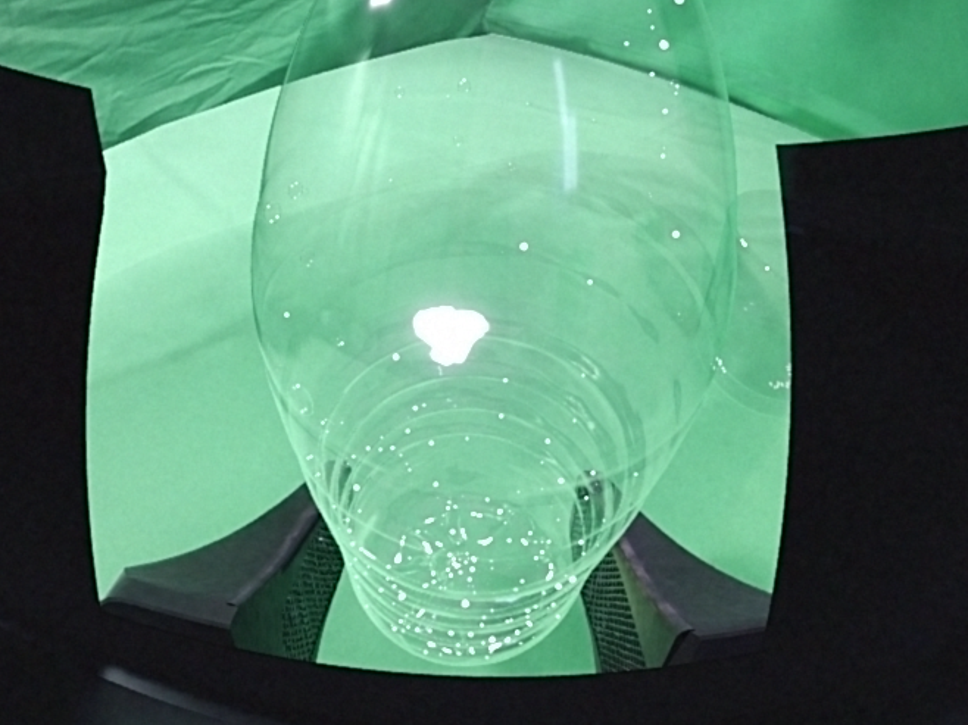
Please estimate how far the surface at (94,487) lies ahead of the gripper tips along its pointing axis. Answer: approx. 0.035 meters
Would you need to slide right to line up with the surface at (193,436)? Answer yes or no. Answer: no
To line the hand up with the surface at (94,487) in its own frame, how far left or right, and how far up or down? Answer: left by 0.158 meters; down by 0.036 meters
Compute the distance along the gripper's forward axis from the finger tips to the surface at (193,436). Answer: approx. 0.066 meters
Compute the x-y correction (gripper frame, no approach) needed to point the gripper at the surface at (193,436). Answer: left by 0.118 meters; down by 0.023 meters
